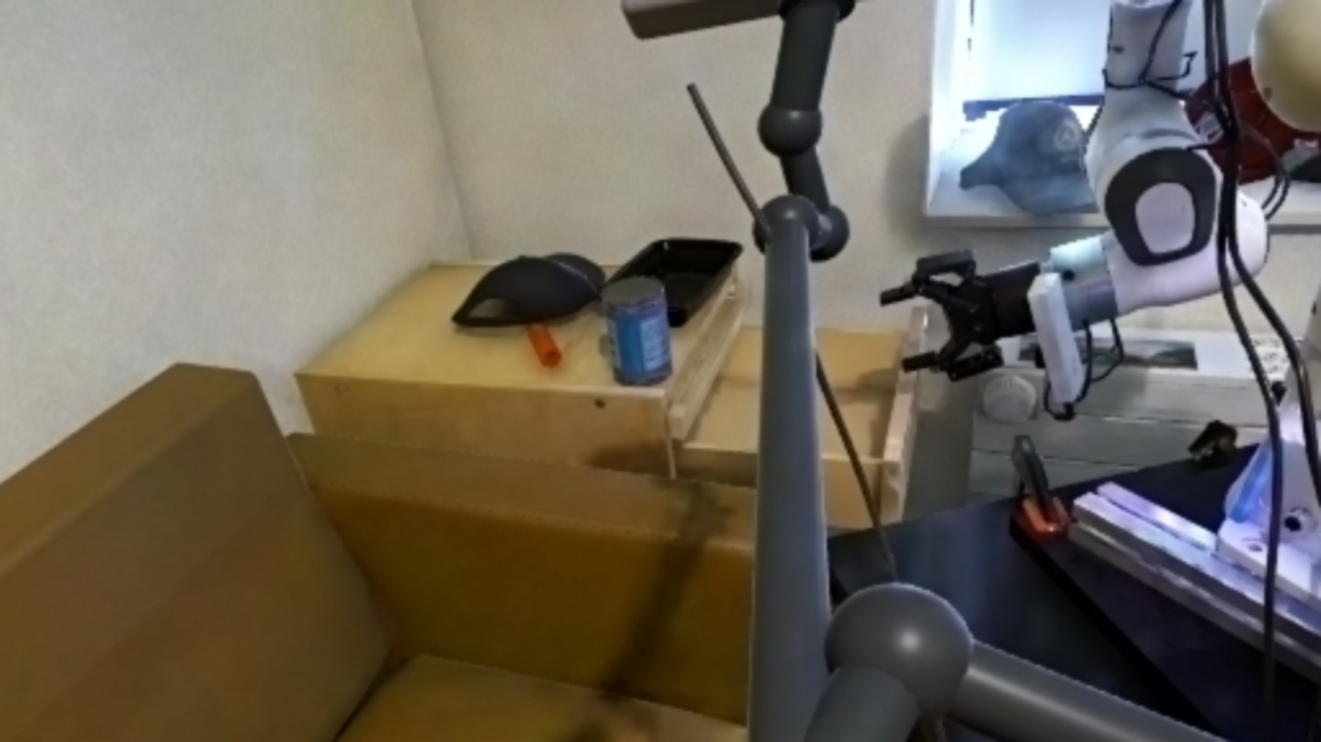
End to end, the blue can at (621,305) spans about 0.13 metres.
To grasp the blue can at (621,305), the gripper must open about 0.07 metres.
